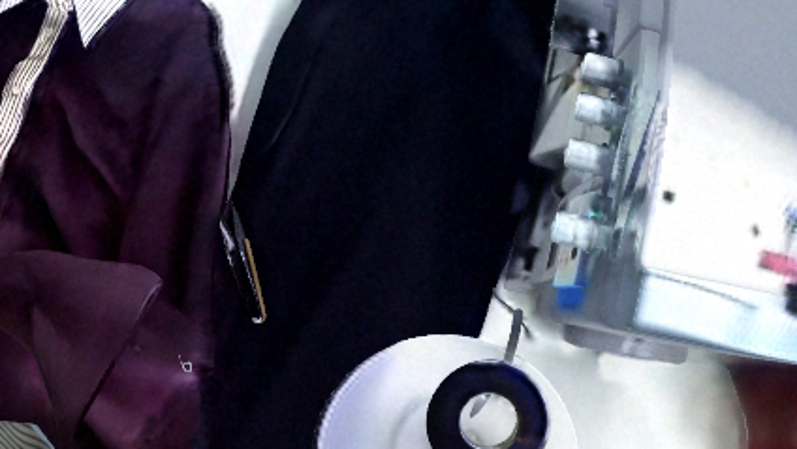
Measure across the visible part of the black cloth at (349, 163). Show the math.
Physical size ≈ 26.0 cm
Edge pixels: (249, 131), (520, 217)
Size in the image = √((520 − 249)² + (217 − 131)²) = 284 px
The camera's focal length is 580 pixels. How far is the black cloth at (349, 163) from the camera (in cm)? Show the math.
Depth = focal length × physical size / size in the image = 580 × 26.0 / 284 = 53.1 cm
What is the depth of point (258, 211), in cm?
51.1
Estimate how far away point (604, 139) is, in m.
0.390
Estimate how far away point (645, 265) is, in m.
0.303
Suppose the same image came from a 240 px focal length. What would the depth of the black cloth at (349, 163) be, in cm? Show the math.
Depth = focal length × physical size / size in the image = 240 × 26.0 / 284 = 22.0 cm
